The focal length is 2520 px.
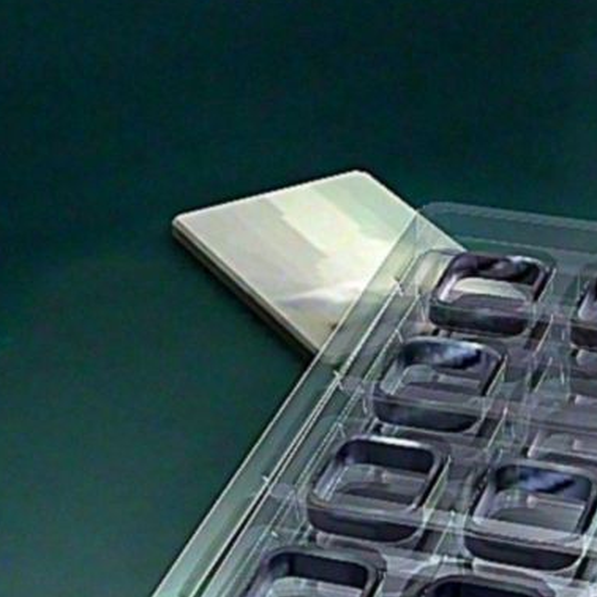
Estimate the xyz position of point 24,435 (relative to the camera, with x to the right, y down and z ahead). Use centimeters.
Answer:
(-11.2, 5.6, 103.4)

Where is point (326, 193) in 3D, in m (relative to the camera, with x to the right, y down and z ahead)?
(0.013, -0.050, 1.202)

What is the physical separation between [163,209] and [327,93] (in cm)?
15.5

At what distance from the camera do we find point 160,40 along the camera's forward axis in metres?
1.396

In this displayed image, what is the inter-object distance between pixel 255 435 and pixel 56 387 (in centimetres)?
9.4

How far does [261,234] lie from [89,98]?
202 millimetres

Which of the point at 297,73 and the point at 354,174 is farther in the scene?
the point at 297,73

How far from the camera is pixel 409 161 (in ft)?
4.109

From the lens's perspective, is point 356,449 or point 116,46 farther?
point 116,46

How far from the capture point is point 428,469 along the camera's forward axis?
87.6cm

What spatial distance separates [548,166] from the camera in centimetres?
124.4

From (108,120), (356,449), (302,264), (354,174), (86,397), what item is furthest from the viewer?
(108,120)

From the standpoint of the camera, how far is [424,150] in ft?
4.145

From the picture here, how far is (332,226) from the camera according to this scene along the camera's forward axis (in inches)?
46.11

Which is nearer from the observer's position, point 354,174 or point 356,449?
point 356,449

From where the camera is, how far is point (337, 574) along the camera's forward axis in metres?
0.820

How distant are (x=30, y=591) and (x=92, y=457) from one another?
94 millimetres

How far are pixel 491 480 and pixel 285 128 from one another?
46.3cm

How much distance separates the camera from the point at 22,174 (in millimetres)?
1249

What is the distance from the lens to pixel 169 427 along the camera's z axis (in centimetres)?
103.7

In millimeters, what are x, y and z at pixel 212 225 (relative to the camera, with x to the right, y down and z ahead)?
(-40, -34, 1175)

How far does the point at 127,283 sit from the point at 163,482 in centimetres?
16.9

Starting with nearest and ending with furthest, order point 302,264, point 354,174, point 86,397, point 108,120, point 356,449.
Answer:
point 356,449 → point 86,397 → point 302,264 → point 354,174 → point 108,120
